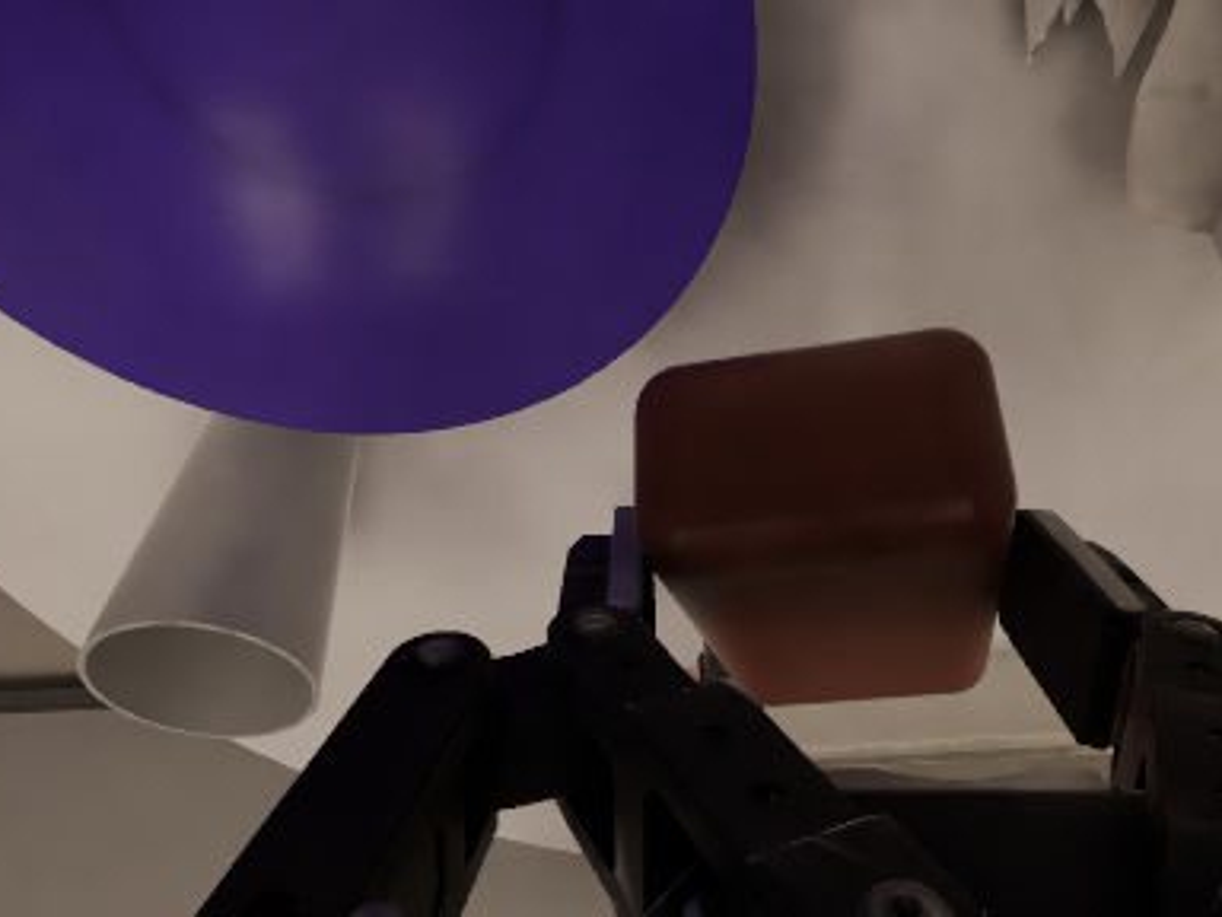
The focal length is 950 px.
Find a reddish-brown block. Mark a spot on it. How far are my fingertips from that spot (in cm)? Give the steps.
Where the fingertips would meet: pixel (818, 552), depth: about 16.8 cm
Reddish-brown block: pixel (758, 466), depth: about 13.4 cm
Forward = object depth - fingertip depth = 13.4 - 16.8 = -3.4 cm
Right of the fingertips: about -1.4 cm
Down from the fingertips: about -1.5 cm
Total distance = sqrt(forward^2 + right^2 + down^2) = sqrt((-3.4)^2 + (-1.4)^2 + (-1.5)^2) = 4.0 cm
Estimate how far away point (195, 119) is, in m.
0.25
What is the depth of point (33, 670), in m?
0.84
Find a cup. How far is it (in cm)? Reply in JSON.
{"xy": [237, 536], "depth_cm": 27.7}
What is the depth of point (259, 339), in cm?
26.6
